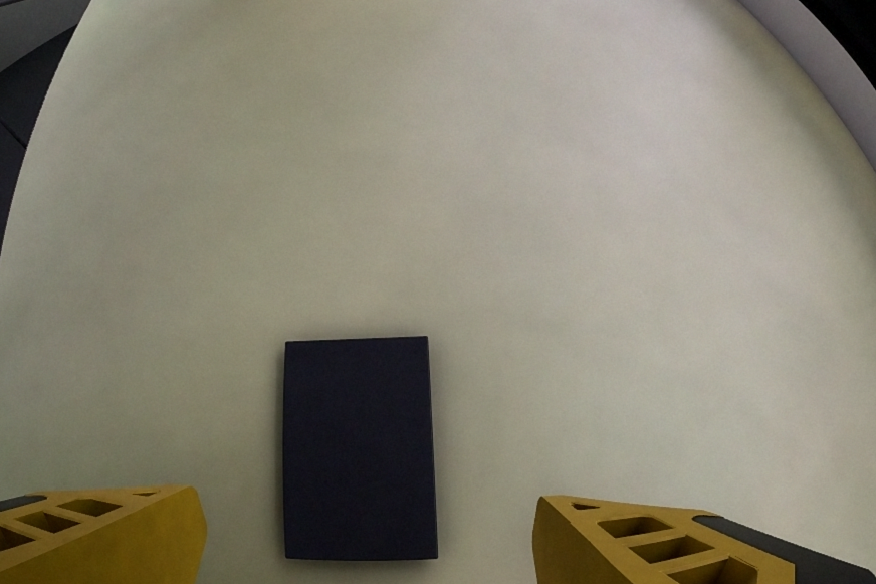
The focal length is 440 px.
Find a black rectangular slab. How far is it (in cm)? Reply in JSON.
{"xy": [341, 481], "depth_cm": 12.8}
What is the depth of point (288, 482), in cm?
12.7
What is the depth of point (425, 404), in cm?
13.5
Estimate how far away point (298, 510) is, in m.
0.125
